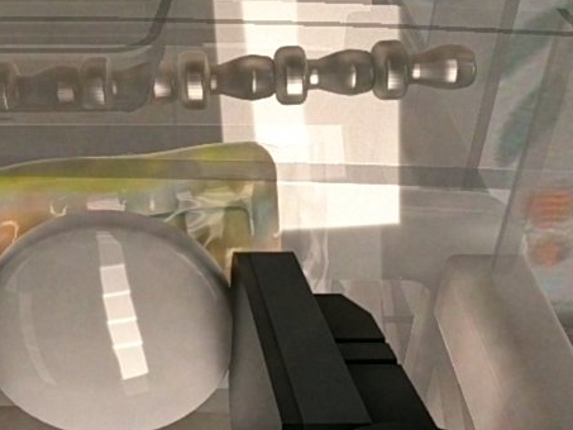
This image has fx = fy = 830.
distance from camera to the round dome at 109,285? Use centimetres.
9.0 cm, roughly.

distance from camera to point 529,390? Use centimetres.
15.2 cm, roughly.

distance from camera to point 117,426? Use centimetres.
10.1 cm, roughly.

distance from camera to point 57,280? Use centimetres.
8.9 cm, roughly.

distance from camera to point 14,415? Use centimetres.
11.8 cm, roughly.

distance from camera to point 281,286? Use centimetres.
8.6 cm, roughly.

